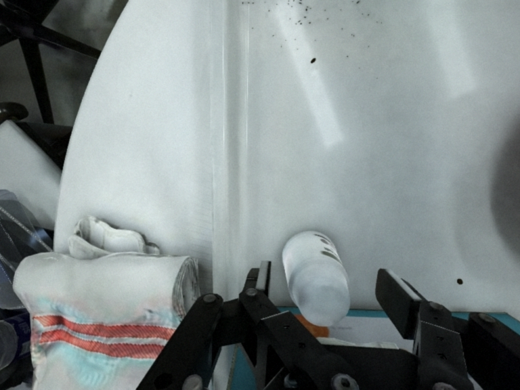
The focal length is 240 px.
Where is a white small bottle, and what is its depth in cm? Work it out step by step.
Position in the image: (317, 270)
Edges: (288, 288), (344, 269)
Size in the image = sqrt((344 - 288)**2 + (288 - 269)**2) = 59 px
Real size ~ 3.8 cm
Depth = focal length * real size / size in the image = 240 * 3.8 / 59 = 15.5 cm
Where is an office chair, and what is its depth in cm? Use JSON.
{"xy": [27, 15], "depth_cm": 72.9}
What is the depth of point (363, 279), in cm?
20.7
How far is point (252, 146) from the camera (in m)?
0.193
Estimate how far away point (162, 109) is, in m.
0.194
